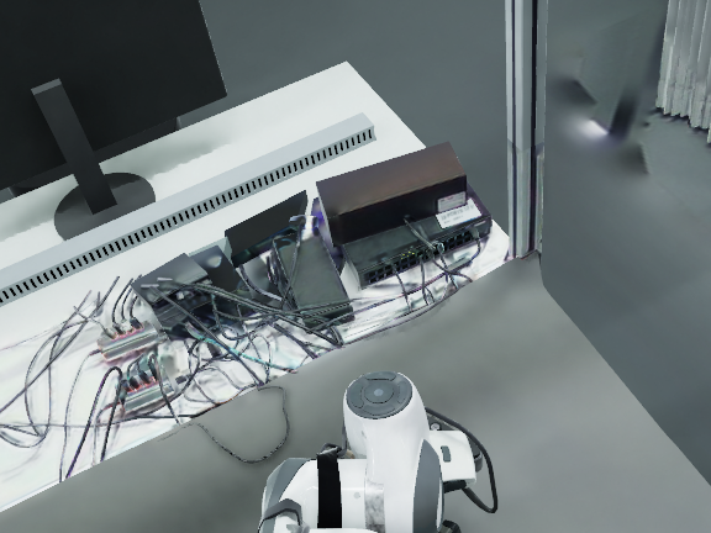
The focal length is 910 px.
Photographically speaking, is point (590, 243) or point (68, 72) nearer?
point (68, 72)

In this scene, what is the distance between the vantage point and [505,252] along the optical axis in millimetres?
1554

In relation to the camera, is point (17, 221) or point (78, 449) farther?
point (17, 221)

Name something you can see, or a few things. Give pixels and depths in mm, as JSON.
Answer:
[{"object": "dark box", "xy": [363, 189], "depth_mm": 1546}, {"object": "network switch", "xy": [462, 225], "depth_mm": 1550}]

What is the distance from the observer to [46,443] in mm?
1422

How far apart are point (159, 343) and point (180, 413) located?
0.438 feet

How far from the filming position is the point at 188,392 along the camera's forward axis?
1.45m

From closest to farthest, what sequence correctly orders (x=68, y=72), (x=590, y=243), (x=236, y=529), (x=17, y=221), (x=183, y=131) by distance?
1. (x=236, y=529)
2. (x=68, y=72)
3. (x=17, y=221)
4. (x=183, y=131)
5. (x=590, y=243)

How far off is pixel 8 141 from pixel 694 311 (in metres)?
1.68

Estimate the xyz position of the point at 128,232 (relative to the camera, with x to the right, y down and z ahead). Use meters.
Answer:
(-0.414, -0.062, 1.663)

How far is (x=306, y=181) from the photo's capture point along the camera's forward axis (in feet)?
5.73

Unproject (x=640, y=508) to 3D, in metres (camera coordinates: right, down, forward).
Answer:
(0.378, 0.322, 1.204)

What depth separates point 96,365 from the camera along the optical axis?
151.3 cm

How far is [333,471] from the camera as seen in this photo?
0.90m

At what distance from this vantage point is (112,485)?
4.407 ft

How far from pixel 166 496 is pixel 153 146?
829 mm

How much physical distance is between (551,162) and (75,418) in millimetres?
1769

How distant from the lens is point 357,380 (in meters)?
0.94
